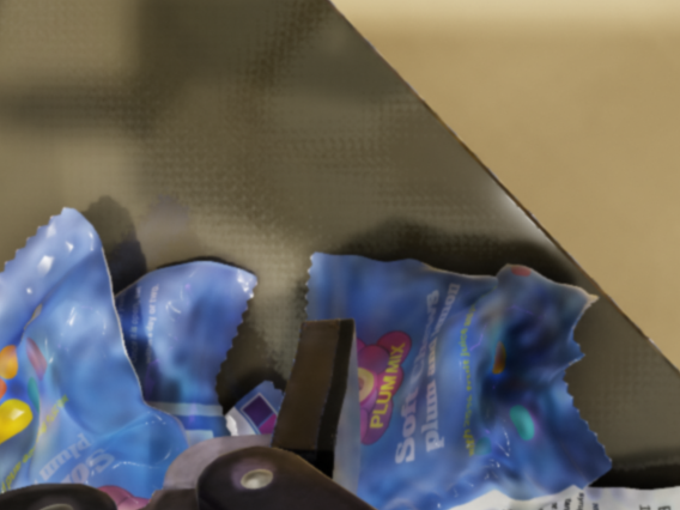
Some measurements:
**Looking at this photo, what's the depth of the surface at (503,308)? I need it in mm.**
approx. 221 mm

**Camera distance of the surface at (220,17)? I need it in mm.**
approx. 247 mm

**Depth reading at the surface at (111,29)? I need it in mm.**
approx. 251 mm

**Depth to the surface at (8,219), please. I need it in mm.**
approx. 257 mm

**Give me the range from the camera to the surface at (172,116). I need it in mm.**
approx. 251 mm

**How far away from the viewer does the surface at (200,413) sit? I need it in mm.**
approx. 239 mm

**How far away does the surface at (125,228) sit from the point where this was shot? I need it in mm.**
approx. 254 mm

